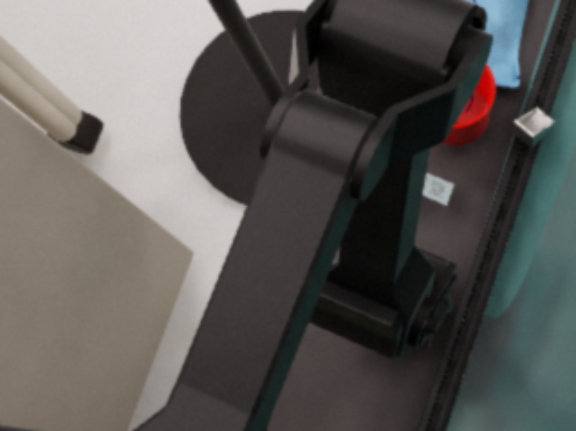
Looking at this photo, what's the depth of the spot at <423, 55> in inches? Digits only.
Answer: 22.3
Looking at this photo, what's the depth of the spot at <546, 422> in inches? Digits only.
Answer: 35.5
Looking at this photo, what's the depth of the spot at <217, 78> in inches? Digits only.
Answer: 70.1
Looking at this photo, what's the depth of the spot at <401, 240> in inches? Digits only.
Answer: 28.2
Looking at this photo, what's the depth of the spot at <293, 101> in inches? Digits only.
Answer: 20.9
